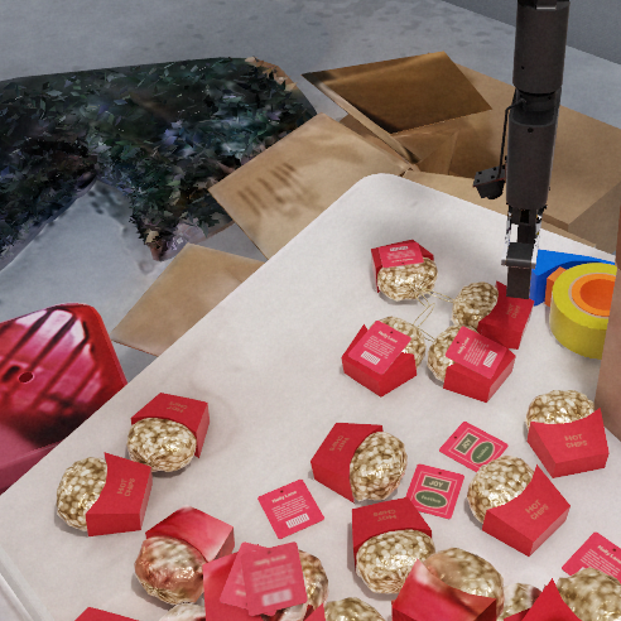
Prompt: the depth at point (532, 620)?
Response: 78.1 centimetres

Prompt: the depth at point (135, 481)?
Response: 103.8 centimetres

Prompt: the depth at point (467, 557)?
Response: 85.7 centimetres

